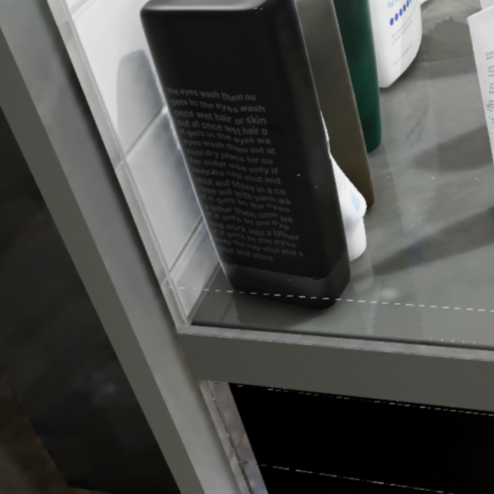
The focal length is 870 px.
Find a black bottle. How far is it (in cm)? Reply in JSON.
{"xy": [250, 91], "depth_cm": 38.2}
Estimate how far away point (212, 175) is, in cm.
42.9
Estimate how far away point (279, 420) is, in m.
0.52
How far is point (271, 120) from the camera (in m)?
0.39
